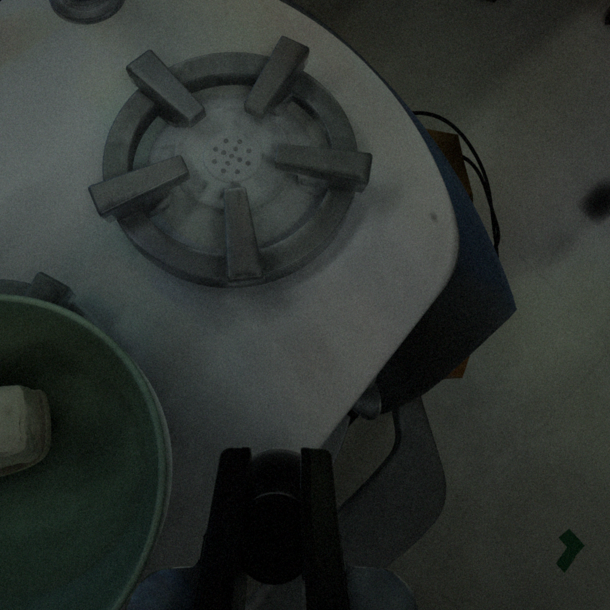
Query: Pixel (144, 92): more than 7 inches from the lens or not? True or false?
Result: true
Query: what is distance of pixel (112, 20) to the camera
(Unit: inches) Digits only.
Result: 11.7
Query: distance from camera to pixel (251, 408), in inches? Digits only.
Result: 9.7
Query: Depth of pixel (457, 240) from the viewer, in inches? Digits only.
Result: 10.7
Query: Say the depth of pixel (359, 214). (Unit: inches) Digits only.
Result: 10.7
